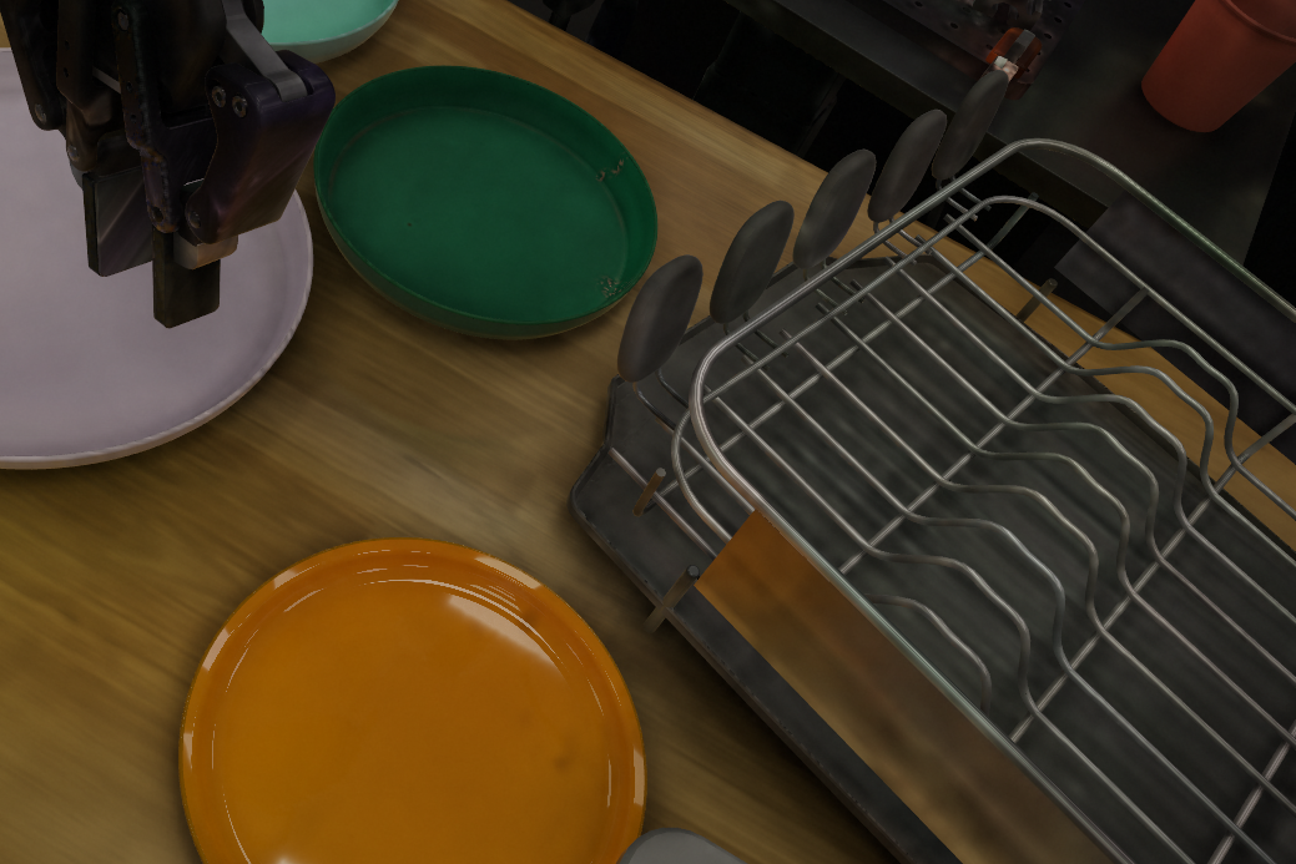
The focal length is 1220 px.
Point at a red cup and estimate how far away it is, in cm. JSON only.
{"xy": [1257, 36], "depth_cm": 71.8}
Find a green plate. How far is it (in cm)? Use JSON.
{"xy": [566, 225], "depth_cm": 65.8}
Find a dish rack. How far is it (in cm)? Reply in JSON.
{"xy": [1032, 688], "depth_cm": 53.0}
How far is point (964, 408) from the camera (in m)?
0.625
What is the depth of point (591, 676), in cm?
50.2
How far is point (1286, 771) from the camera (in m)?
0.533
